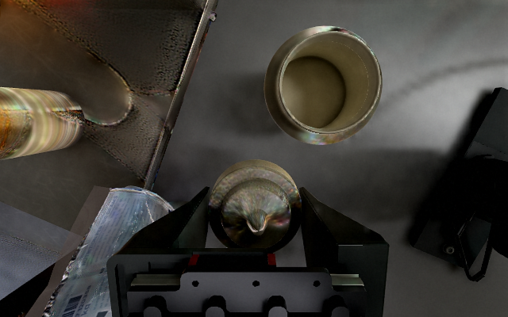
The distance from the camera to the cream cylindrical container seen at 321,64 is 273 mm.
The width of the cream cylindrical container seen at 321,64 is 65 mm.
